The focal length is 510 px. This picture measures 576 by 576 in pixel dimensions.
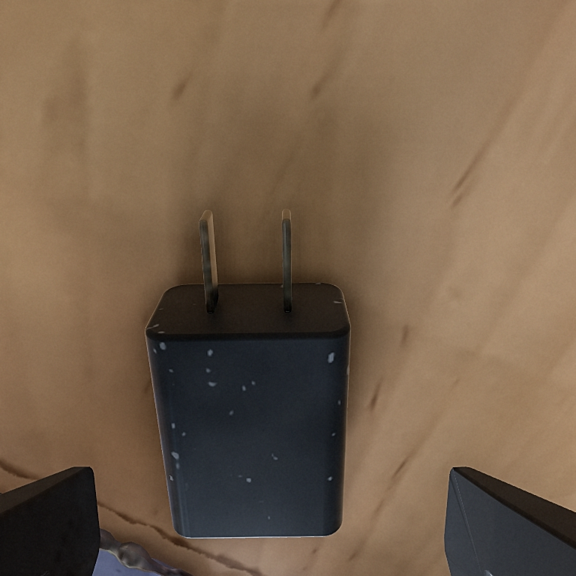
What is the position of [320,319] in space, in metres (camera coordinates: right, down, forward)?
(0.005, 0.005, 0.082)

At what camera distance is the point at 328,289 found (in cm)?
9.2

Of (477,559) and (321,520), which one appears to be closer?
(477,559)

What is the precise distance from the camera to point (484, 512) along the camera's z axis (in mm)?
62

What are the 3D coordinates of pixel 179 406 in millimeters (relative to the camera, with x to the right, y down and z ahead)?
(-17, 19, 83)

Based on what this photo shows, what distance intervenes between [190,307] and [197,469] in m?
0.028

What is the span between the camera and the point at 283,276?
3.19 inches

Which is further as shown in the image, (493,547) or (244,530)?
(244,530)

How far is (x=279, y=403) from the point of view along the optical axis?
8.2 cm

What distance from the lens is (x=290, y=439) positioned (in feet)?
0.280

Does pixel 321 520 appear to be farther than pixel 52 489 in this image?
Yes

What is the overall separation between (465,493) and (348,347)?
0.026 m

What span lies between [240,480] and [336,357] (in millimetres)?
29

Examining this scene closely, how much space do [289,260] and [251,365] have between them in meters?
0.017

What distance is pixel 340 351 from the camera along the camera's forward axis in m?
0.079

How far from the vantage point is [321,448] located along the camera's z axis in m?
0.086

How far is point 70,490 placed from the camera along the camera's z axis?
0.067 meters

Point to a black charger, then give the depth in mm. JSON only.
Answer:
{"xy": [240, 406], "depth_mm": 83}
